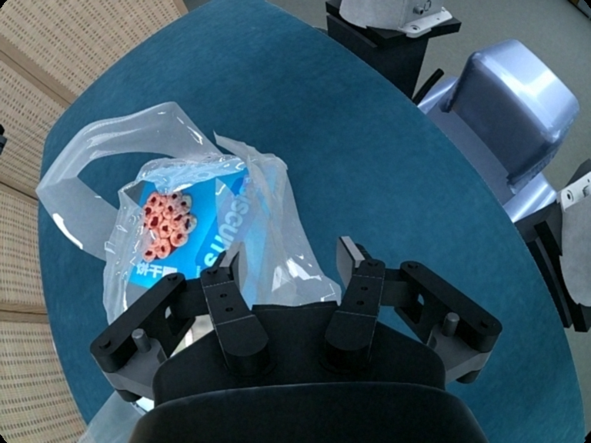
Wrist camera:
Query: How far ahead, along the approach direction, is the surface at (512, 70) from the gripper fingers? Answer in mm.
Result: The surface at (512, 70): 143 mm.
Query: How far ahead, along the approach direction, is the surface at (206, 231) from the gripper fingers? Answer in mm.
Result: The surface at (206, 231): 65 mm.
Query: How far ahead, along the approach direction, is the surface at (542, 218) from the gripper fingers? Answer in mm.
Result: The surface at (542, 218): 42 mm.
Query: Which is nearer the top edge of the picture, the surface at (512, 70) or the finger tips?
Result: The surface at (512, 70) is closer to the top edge than the finger tips.
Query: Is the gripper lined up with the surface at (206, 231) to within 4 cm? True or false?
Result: False
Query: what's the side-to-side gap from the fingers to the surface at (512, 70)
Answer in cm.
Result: Estimate: 35.2 cm right.
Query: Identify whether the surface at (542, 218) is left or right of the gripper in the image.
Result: Right.
